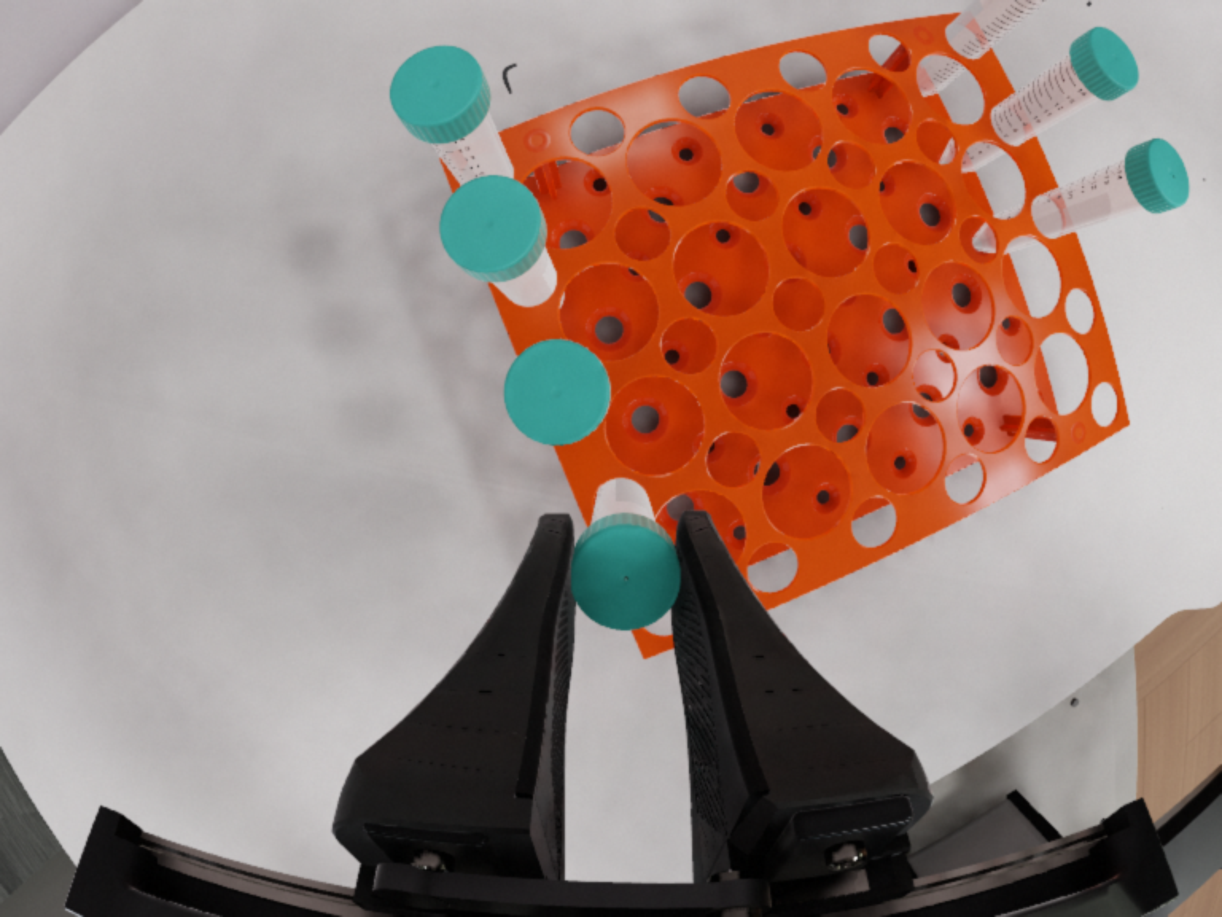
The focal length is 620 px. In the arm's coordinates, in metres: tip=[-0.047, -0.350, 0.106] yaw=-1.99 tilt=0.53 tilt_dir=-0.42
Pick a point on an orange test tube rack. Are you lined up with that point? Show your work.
Orange test tube rack: pixel (809, 300)
Going straight down, the gripper lands at: (618, 479)
Gap right in the picture ≈ 0.073 m
Gap up in the picture ≈ 0.067 m
Picture right, in the arm's axes = (cos(yaw), sin(yaw)) = (cos(-1.99), sin(-1.99)) = (-0.407, -0.913)
Picture up, in the arm's axes = (-sin(yaw), cos(yaw)) = (0.913, -0.407)
Move = gap right × picture right + gap up × picture up = 0.073 × (-0.407, -0.913) + 0.067 × (0.913, -0.407) = (0.031, -0.094) m
Target = tip + move = (-0.047, -0.350) + (0.031, -0.094) = (-0.016, -0.444) m
Length of the move = √(0.031² + (-0.094)²) = 0.099 m
Lined up (within 0.02 m)? 0.099 ≥ 0.02, so no
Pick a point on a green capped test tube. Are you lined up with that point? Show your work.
Green capped test tube: pixel (1068, 91)
Going straight down, the gripper lands at: (618, 479)
Gap right in the picture ≈ 0.136 m
Gap up in the picture ≈ 0.126 m
Picture right, in the arm's axes = (cos(yaw), sin(yaw)) = (cos(-1.99), sin(-1.99)) = (-0.407, -0.913)
Picture up, in the arm's axes = (-sin(yaw), cos(yaw)) = (0.913, -0.407)
Move = gap right × picture right + gap up × picture up = 0.136 × (-0.407, -0.913) + 0.126 × (0.913, -0.407) = (0.060, -0.175) m
Target = tip + move = (-0.047, -0.350) + (0.060, -0.175) = (0.013, -0.525) m
Length of the move = √(0.060² + (-0.175)²) = 0.185 m
Lined up (within 0.02 m)? 0.185 ≥ 0.02, so no
